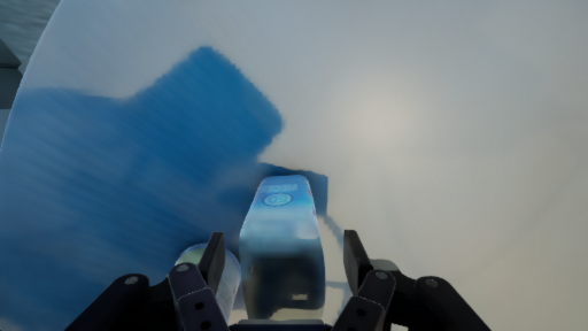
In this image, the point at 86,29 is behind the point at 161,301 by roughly 3 inches.
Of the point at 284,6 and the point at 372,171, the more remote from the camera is the point at 372,171.
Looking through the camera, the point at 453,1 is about 8 inches away.
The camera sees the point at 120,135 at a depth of 9 inches.
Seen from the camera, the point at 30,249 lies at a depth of 10 inches.
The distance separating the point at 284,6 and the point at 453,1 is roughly 4 inches.
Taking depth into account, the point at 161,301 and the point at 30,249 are 8 inches apart.
